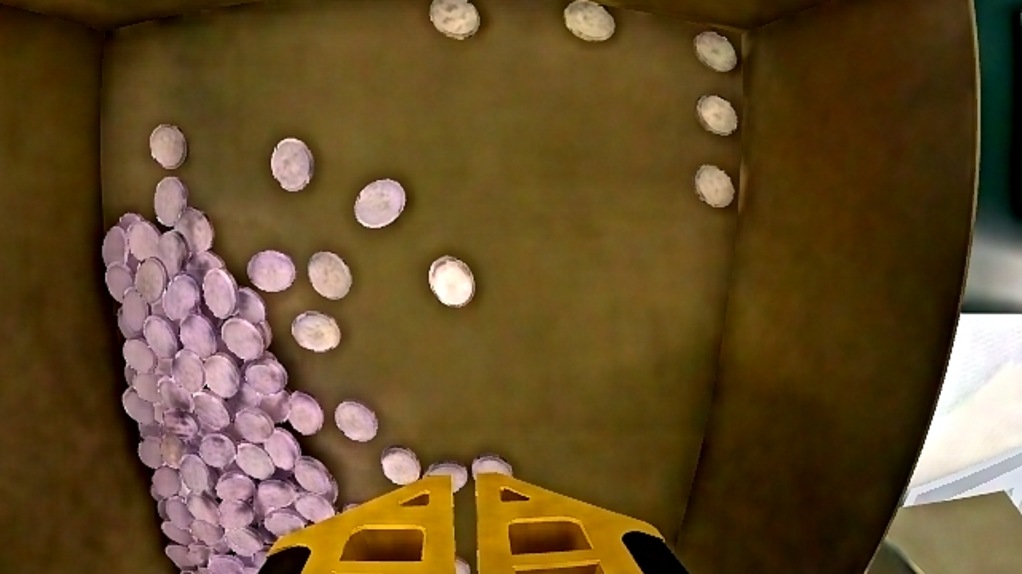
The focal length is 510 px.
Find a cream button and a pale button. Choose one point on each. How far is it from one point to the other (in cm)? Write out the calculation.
Cream button: at (600, 23), depth ≈ 10.1 cm
Pale button: at (375, 209), depth ≈ 11.3 cm
Offset in the image plane ≈ 6.8 cm
Depth offset = 11.3 - 10.1 = 1.2 cm
Total distance = sqrt(offset in the image plane^2 + depth offset^2) = sqrt(6.8^2 + 1.2^2) = 6.9 cm
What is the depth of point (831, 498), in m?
0.080
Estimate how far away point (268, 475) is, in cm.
13.0
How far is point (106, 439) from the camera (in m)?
0.116
